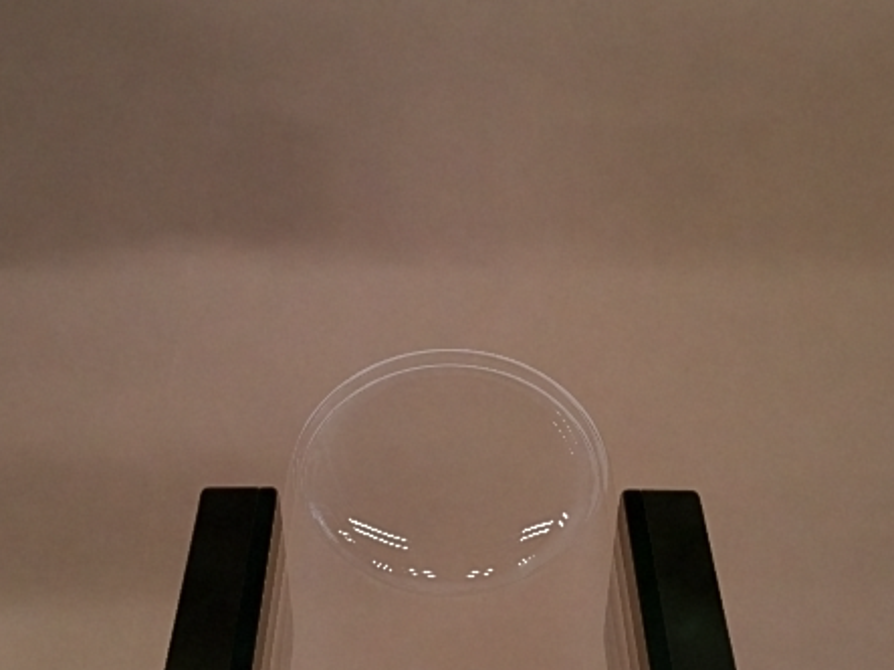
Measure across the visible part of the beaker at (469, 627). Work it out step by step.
Actual size ≈ 3.1 cm
Edges: (268, 627), (633, 627)
Apparent size = 633 - 268 = 365 px
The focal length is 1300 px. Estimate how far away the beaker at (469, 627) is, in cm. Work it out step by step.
Depth = focal length * actual size / apparent size = 1300 * 3.1 / 365 = 11.0 cm
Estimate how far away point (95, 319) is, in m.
0.178
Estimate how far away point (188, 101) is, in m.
0.159
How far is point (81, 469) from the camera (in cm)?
19.5
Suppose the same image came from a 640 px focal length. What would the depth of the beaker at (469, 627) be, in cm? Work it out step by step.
Depth = focal length * actual size / apparent size = 640 * 3.1 / 365 = 5.4 cm
